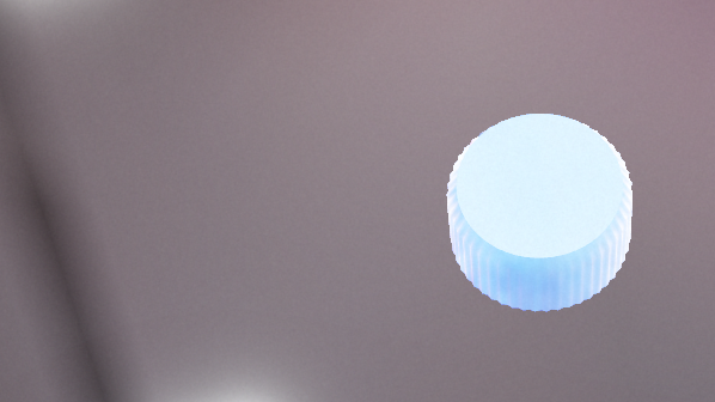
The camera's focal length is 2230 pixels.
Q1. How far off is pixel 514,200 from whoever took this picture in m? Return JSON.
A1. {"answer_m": 0.362}

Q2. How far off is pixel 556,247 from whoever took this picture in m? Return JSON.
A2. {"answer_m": 0.357}

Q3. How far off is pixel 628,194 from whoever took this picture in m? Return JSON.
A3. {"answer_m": 0.363}

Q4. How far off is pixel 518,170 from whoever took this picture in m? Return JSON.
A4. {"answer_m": 0.365}

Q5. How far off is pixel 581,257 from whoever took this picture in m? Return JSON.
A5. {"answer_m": 0.358}

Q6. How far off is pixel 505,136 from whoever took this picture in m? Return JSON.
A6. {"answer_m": 0.368}

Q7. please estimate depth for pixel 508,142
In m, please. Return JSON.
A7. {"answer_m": 0.367}

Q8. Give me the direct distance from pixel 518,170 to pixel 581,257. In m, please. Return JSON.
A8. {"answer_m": 0.018}

